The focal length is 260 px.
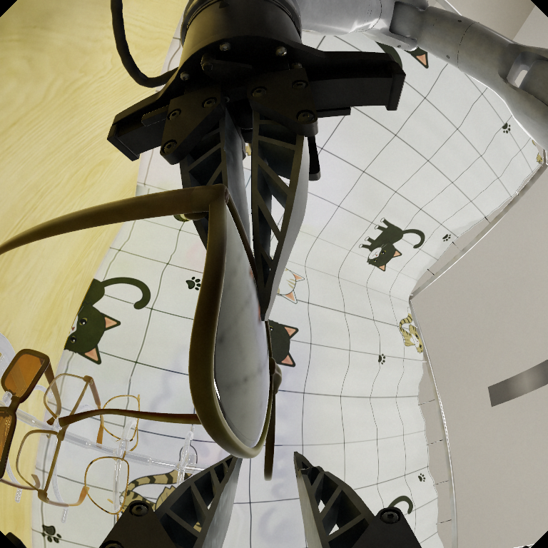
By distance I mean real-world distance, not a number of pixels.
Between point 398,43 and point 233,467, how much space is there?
0.513 meters

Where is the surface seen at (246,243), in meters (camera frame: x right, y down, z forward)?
(-0.007, -0.008, 0.069)

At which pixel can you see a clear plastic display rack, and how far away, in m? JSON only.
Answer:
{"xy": [123, 442], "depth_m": 0.152}

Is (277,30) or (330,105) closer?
(277,30)

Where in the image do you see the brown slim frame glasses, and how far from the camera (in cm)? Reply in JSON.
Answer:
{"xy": [43, 441], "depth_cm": 11.8}

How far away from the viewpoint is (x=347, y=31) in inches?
7.16

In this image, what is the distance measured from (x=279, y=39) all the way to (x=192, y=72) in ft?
0.124

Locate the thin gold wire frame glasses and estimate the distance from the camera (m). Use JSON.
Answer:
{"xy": [101, 477], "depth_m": 0.126}

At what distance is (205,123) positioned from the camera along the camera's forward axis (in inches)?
3.14

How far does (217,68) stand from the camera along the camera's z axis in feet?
0.241

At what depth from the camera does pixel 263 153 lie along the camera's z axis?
87 millimetres

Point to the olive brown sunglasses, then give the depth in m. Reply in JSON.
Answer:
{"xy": [237, 408], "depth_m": 0.045}

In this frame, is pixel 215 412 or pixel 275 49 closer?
pixel 215 412

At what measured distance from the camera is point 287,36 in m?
0.076

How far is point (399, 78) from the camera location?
0.077 metres

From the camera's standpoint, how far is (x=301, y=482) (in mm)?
78

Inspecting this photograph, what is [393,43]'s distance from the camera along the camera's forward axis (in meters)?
0.257

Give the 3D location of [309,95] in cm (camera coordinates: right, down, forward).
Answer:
(1.2, -6.0, 7.2)

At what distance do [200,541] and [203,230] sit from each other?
0.312ft

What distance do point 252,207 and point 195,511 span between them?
0.113 meters

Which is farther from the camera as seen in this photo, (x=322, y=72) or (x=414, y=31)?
(x=414, y=31)
